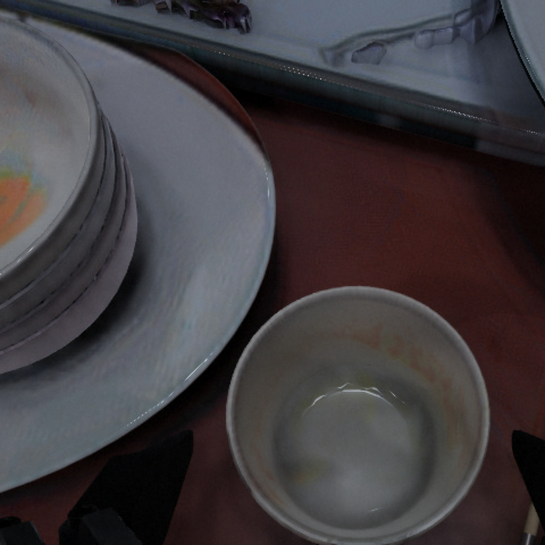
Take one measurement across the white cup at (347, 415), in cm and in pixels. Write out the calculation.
Physical size ≈ 7.2 cm
Endpoints: (225, 415), (490, 415)
Size in the image = 490 − 225 = 265 px
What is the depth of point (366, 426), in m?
0.241
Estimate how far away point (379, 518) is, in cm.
22.6
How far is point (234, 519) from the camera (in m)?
0.235
